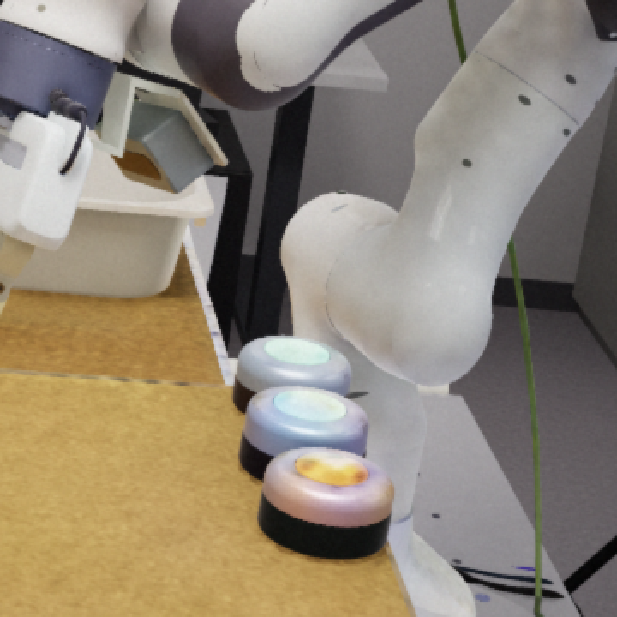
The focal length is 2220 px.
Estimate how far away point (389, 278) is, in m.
1.74
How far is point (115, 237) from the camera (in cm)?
209.8
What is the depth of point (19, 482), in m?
1.24
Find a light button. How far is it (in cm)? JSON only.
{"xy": [345, 533], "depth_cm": 118.6}
